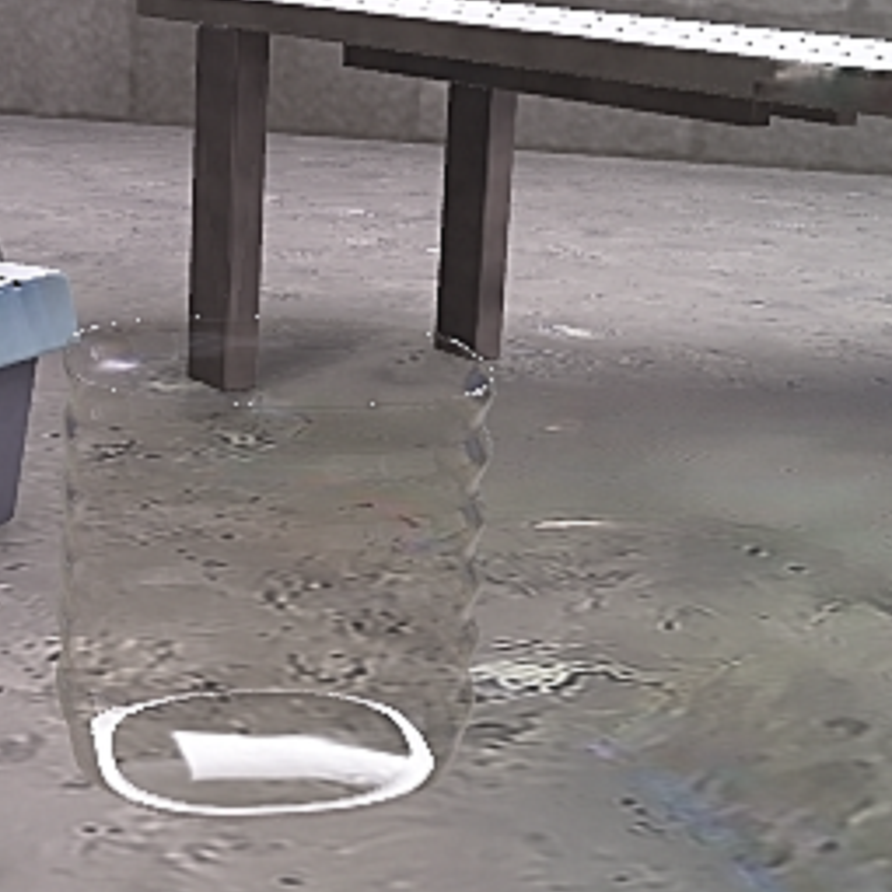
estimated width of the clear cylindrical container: 14.3 centimetres
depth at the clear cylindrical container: 61.7 centimetres
